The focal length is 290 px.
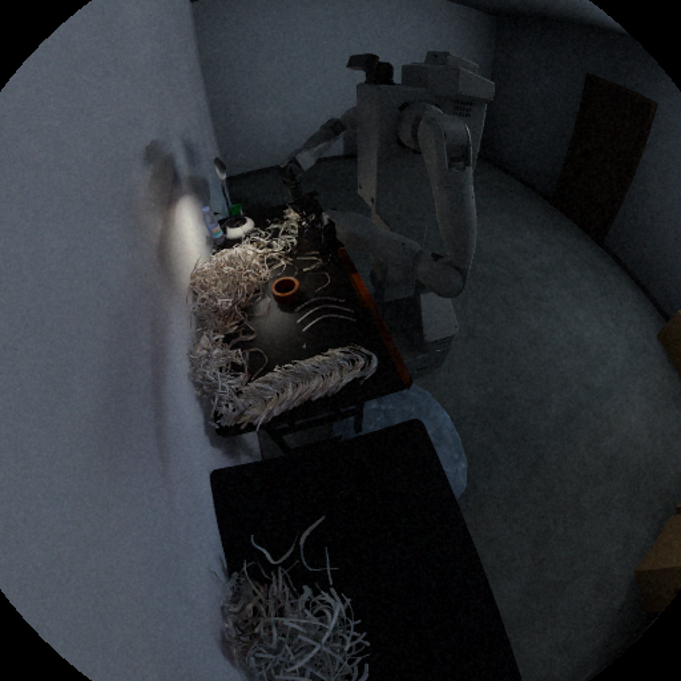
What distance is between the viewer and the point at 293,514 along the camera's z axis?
604 millimetres

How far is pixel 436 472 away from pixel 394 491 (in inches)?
4.64

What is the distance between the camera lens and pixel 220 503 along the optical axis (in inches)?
24.16

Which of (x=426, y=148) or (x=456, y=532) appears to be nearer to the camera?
(x=456, y=532)

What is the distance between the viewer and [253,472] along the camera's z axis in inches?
26.21

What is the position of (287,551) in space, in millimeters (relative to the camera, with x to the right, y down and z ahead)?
(-123, 492, 547)

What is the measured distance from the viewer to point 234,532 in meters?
0.570

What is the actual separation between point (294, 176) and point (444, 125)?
66.9 centimetres

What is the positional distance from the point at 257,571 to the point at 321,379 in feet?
1.779

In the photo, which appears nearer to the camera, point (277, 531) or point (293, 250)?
point (277, 531)

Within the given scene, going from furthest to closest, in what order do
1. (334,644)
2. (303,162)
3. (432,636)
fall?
1. (303,162)
2. (432,636)
3. (334,644)

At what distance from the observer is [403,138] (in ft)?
2.219

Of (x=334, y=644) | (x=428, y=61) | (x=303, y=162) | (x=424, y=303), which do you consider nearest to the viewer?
(x=334, y=644)

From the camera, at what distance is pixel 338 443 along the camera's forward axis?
27.97 inches

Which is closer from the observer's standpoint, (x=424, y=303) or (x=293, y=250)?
(x=293, y=250)

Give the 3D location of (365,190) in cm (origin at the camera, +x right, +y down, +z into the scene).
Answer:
(8.5, -52.0, 91.6)

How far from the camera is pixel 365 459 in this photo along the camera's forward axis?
68.2 centimetres

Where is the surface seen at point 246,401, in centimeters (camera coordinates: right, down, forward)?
(-26.2, 16.9, 77.1)

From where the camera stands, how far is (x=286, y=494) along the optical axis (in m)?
0.634

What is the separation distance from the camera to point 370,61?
0.497 metres

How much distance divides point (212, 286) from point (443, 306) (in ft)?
3.478

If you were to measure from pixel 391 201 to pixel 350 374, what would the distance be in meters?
0.572

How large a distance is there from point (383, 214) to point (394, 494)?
0.840 m
